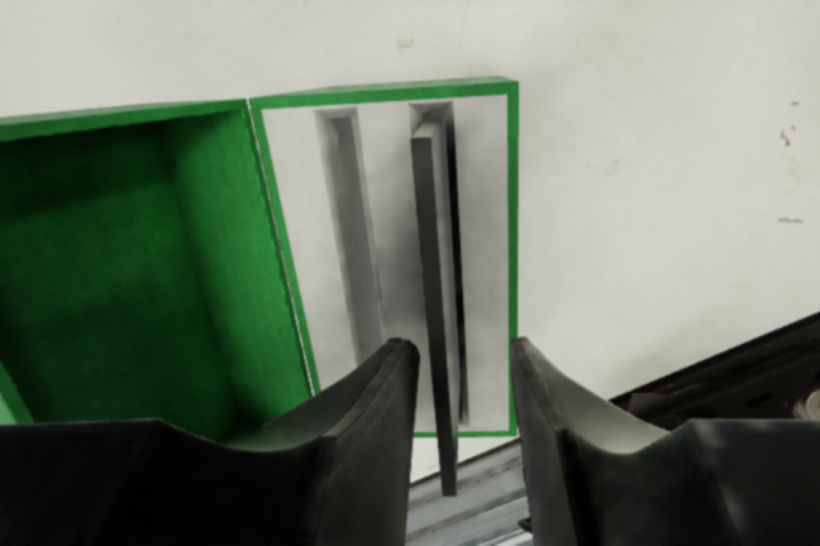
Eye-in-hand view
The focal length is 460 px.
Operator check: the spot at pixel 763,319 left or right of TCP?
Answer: right
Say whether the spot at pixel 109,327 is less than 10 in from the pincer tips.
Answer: yes
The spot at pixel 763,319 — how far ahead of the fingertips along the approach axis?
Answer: 0.082 m
